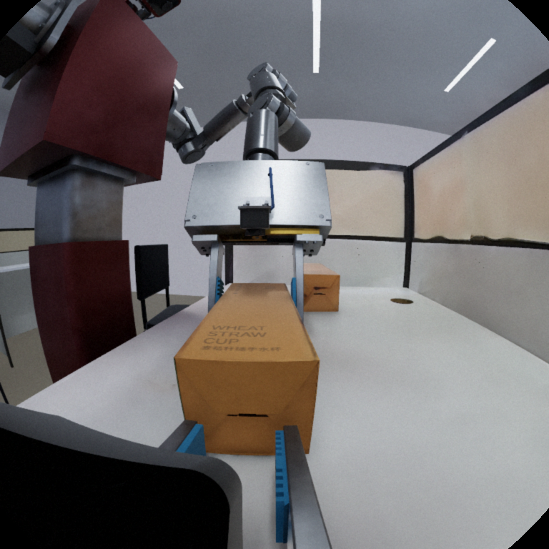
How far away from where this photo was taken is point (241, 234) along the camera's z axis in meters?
0.24

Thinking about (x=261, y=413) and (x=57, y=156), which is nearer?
(x=261, y=413)

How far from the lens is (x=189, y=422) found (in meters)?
0.09

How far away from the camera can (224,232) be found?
0.24 meters

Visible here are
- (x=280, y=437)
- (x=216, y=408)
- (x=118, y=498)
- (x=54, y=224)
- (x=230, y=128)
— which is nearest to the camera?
(x=118, y=498)

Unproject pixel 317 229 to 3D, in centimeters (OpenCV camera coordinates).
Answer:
(4.1, -4.3, 23.2)

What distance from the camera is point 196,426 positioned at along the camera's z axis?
86mm

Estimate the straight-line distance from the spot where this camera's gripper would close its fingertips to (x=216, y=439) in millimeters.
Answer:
32

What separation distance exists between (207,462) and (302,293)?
8.17 inches

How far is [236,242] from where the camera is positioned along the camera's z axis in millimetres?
253

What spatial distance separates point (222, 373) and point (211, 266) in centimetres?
13.8

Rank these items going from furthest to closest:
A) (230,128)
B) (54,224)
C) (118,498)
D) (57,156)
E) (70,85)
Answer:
(230,128) → (54,224) → (57,156) → (70,85) → (118,498)

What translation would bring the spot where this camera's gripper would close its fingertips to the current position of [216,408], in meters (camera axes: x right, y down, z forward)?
(-0.014, -0.009, 0.019)

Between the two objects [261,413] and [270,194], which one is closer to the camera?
[261,413]

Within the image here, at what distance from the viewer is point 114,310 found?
0.33 metres

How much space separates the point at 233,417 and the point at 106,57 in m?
0.44

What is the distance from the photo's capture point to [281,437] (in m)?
0.08

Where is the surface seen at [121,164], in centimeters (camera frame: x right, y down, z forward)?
(-22.8, -16.3, 29.5)

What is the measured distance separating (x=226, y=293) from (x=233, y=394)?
5.77 inches

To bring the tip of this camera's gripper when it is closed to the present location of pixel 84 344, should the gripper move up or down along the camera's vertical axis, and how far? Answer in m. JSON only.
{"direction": "down", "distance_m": 0.022}

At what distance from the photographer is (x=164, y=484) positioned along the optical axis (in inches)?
0.62

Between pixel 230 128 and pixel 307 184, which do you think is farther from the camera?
pixel 230 128

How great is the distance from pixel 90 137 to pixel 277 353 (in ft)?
1.11

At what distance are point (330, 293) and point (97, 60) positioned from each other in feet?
1.68

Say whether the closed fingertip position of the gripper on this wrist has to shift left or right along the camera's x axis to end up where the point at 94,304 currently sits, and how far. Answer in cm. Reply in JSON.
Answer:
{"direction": "left", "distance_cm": 23.6}

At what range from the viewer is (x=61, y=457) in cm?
1.5

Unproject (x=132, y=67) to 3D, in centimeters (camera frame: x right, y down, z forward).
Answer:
(-22.9, -33.3, 25.4)
